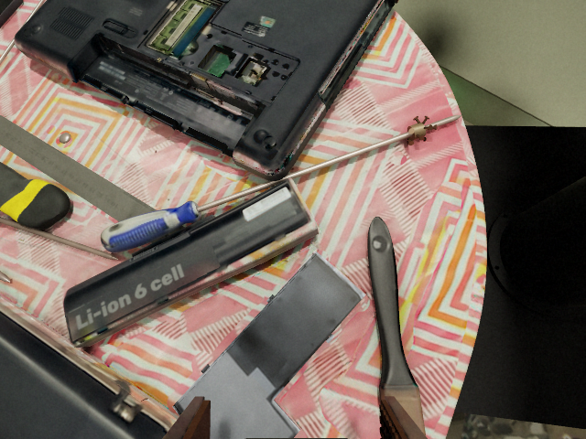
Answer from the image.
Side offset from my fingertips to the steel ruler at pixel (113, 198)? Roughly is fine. Left: 17 centimeters
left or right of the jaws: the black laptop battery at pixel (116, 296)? Left
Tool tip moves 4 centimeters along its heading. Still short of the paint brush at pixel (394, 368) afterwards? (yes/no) Yes
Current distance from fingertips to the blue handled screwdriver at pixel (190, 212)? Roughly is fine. About 16 centimeters
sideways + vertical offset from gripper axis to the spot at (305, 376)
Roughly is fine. Right: 1 centimeter and down: 2 centimeters
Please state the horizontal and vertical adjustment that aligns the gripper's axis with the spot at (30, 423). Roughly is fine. Left: 18 centimeters and down: 5 centimeters
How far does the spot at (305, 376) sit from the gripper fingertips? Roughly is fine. About 8 centimeters
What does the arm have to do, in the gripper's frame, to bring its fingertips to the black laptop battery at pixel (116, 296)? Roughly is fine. Left: 14 centimeters, up: 4 centimeters and forward: 9 centimeters
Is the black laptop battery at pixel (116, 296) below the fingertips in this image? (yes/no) No
